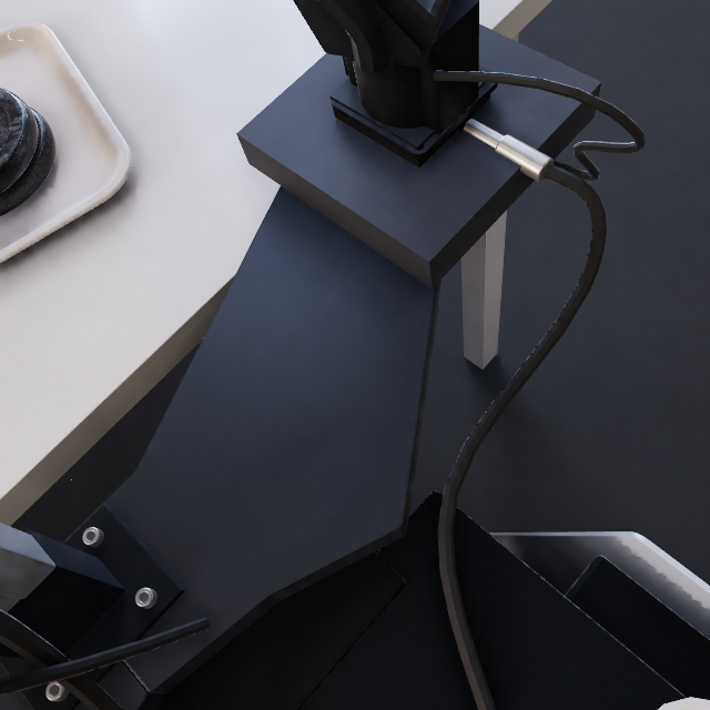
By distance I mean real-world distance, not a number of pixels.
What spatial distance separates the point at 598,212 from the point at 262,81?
0.25 metres

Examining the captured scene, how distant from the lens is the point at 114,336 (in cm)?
40.5

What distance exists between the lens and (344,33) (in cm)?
30.0

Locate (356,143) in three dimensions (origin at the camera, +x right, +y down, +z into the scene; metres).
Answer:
(0.001, -0.113, 0.383)

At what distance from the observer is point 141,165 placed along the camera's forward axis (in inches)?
18.07

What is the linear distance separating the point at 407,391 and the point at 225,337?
0.329 feet

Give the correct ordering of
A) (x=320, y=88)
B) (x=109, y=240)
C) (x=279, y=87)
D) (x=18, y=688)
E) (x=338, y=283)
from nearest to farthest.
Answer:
(x=18, y=688) → (x=338, y=283) → (x=320, y=88) → (x=109, y=240) → (x=279, y=87)

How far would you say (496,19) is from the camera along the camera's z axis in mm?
469

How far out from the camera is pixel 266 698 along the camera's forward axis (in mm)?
311

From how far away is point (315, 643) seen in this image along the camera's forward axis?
0.32 metres

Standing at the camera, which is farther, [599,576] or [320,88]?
[320,88]

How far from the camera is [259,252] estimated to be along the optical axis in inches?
15.51

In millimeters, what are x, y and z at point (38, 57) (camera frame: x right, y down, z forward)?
(-227, -214, 514)

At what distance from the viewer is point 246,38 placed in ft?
1.63

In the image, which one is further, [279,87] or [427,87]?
[279,87]

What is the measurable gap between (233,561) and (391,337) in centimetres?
13.0

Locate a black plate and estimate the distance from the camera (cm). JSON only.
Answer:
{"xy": [31, 174], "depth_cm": 44.5}

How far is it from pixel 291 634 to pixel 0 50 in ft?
1.51
